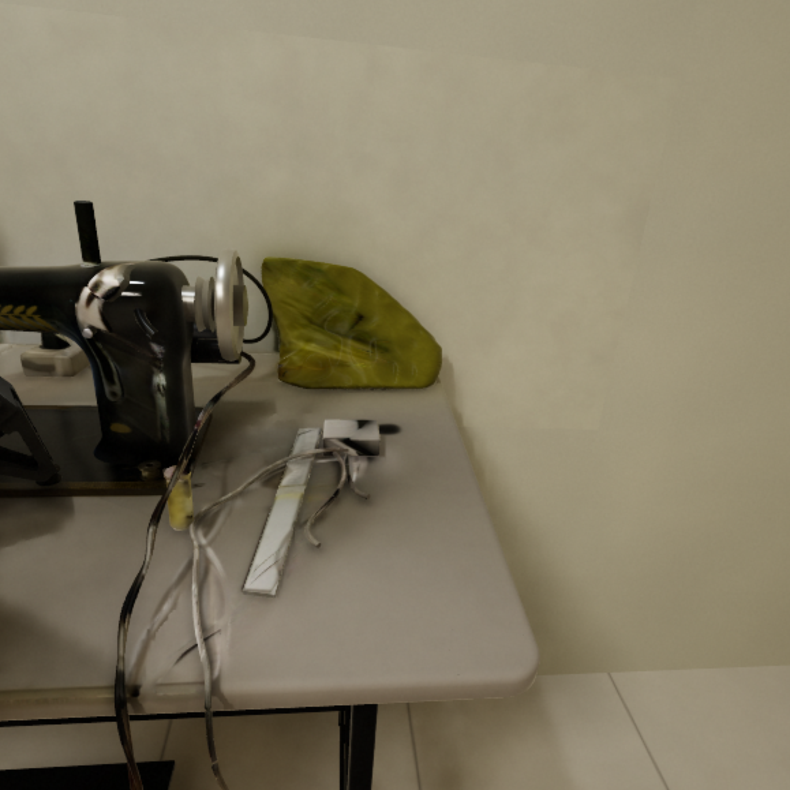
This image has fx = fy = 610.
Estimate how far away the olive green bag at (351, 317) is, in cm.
86.2
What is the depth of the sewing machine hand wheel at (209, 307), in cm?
55.4
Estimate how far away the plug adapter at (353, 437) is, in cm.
65.3
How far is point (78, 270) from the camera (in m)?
0.54
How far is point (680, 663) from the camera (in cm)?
135.4
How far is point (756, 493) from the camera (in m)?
1.17
